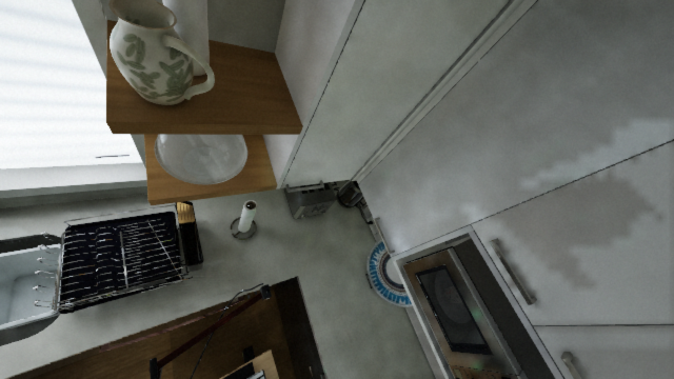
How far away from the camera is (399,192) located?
0.939 meters

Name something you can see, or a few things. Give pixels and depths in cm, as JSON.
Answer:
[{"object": "cabinet door", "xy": [381, 96], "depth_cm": 67.1}, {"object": "leaf patterned jug", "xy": [160, 82], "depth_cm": 44.2}]

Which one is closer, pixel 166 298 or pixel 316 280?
pixel 166 298

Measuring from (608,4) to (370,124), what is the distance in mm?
553

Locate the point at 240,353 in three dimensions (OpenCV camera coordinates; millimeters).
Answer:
(-745, 1266, 1733)

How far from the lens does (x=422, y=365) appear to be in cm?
135.5

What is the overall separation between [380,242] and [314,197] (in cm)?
53.1

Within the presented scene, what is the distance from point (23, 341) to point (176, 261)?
48.8cm

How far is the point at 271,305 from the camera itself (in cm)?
197.3

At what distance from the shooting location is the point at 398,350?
4.397 ft

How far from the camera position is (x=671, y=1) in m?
0.379

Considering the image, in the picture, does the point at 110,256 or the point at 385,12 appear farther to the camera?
the point at 110,256

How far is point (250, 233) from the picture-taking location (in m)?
1.309

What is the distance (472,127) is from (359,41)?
422 millimetres

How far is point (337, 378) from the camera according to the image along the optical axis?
1.141 metres

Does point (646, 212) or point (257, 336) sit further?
point (257, 336)

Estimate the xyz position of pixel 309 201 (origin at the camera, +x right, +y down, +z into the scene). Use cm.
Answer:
(-16.8, 7.3, 134.8)

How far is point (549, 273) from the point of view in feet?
1.838
